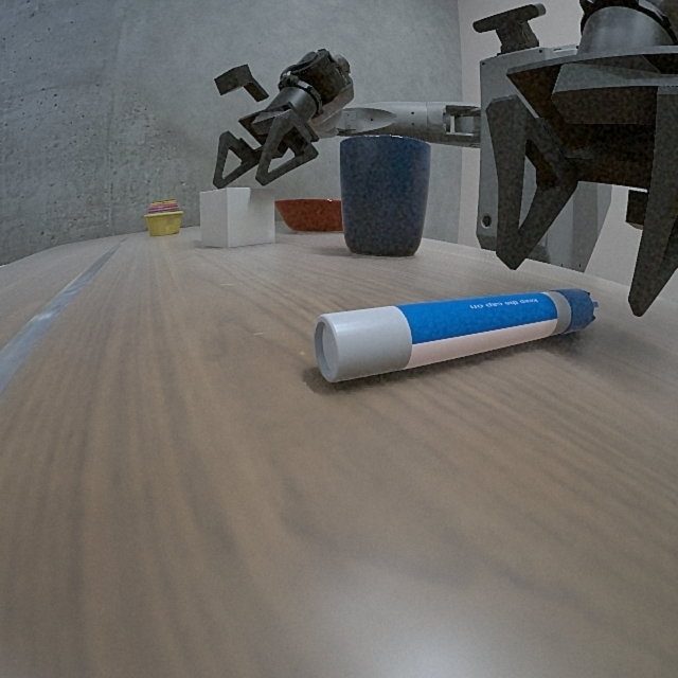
I need to know: is the white cube near <238, 227> nearer the camera than the red bowl near <322, 214> is? (Y/N) Y.
does the dark blue mug near <374, 199> sit closer to the lens than the blue white marker near <487, 319> does
(Y/N) N.
Which is further off, point <506, 173> or point <272, 60>? Point <272, 60>.
Between point <228, 589> and point <120, 408>, what's closest to the camera? Point <228, 589>.
